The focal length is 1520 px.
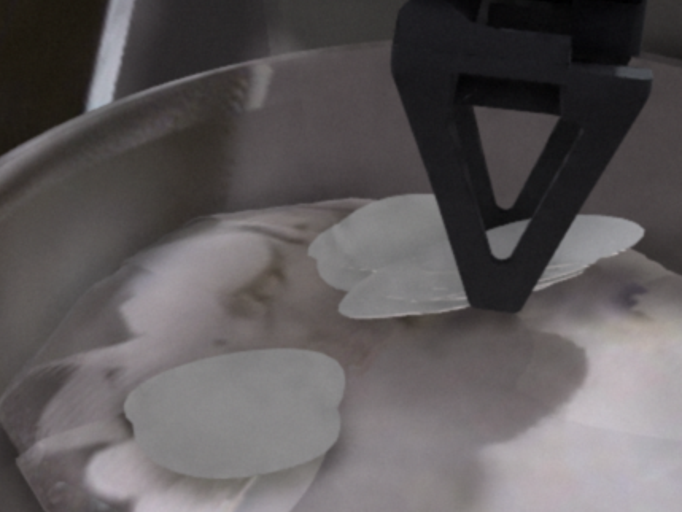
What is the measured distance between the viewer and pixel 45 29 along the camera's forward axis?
638mm

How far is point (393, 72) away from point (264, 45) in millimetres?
341

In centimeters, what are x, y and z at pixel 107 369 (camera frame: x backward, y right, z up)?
(-49.3, -7.5, -3.7)

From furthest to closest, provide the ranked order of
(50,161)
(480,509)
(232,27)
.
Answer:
(232,27)
(50,161)
(480,509)

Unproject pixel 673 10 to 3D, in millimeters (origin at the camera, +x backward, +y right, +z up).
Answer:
(-559, 122, 90)

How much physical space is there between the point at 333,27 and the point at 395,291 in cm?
27.3

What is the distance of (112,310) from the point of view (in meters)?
0.525

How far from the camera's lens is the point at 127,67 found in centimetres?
67.6

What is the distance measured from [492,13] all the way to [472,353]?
0.345ft

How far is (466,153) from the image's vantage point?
0.476 meters

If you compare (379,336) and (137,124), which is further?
(137,124)

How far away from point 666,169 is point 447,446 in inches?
6.85

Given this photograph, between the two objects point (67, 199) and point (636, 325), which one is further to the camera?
point (67, 199)

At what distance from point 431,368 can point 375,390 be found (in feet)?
0.064

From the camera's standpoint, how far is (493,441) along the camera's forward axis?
0.439m

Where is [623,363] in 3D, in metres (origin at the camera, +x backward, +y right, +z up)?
(-0.464, 0.086, -0.033)

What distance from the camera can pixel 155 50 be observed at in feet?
2.246

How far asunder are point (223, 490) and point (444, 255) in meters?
0.097

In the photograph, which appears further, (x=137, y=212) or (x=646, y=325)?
(x=137, y=212)

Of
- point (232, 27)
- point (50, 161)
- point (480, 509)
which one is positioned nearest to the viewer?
point (480, 509)

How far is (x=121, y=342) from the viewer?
1.655ft

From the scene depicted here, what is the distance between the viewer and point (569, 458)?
1.409ft

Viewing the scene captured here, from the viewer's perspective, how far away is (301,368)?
474mm
